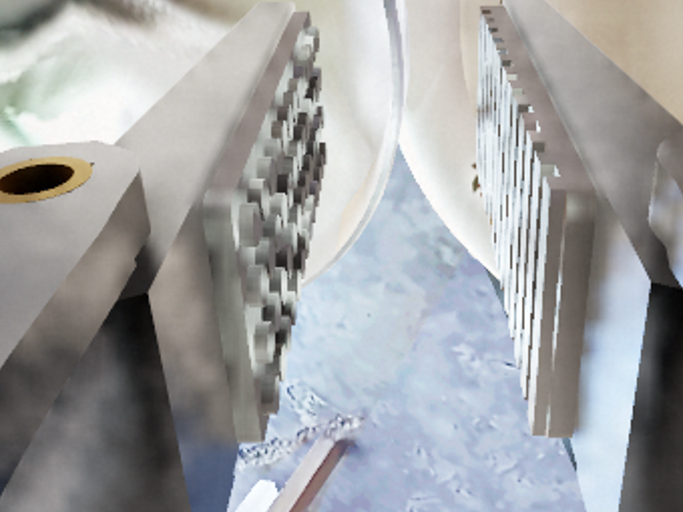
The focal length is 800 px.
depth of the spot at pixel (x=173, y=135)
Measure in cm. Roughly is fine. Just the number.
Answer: 6
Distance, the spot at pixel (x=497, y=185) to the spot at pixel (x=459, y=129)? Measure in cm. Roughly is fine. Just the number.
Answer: 15
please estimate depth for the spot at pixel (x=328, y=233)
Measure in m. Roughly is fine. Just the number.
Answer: 0.16
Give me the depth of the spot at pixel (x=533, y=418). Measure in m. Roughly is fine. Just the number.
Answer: 0.06
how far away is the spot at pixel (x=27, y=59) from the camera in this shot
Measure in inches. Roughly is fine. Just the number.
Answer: 7
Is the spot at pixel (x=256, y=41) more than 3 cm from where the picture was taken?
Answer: Yep
